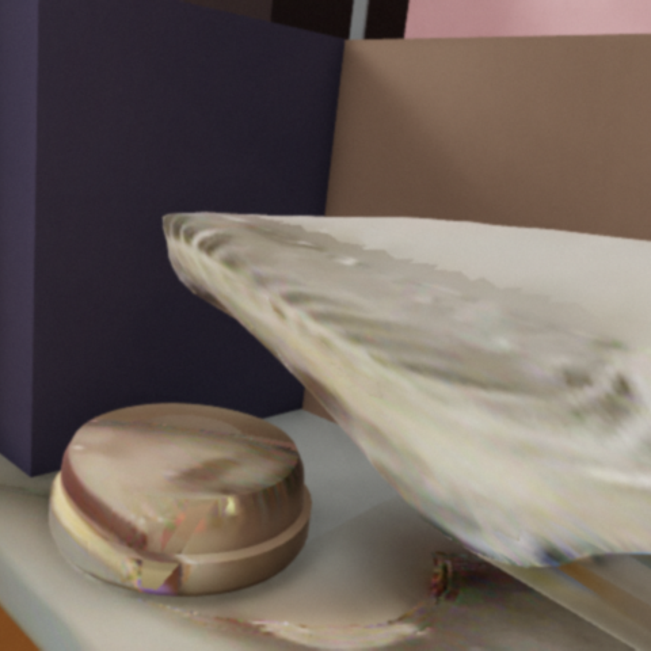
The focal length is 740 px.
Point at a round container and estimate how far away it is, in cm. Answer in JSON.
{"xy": [141, 506], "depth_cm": 32.5}
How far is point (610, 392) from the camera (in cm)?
21.0
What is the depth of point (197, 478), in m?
0.341
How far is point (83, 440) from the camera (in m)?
0.374
